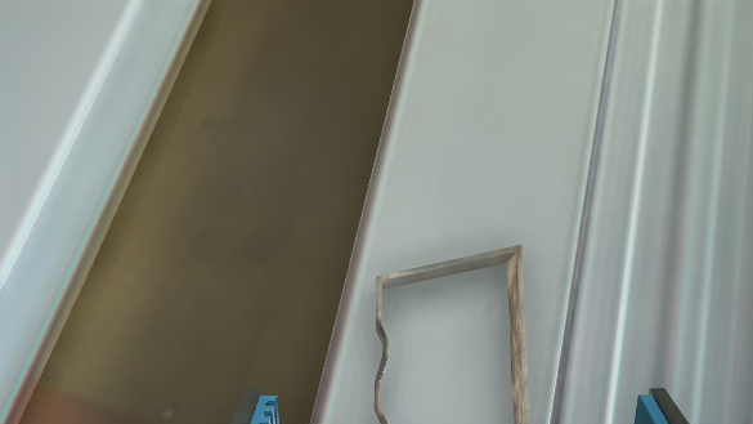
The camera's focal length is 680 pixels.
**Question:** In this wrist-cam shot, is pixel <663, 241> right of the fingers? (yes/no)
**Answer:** yes

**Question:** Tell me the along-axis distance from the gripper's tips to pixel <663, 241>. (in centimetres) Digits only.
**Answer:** 6.8

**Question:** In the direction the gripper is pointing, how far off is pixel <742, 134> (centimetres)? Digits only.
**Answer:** 9.0

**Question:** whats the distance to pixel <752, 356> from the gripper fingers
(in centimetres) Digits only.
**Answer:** 10.3

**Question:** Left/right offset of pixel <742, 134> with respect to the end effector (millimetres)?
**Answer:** right by 101

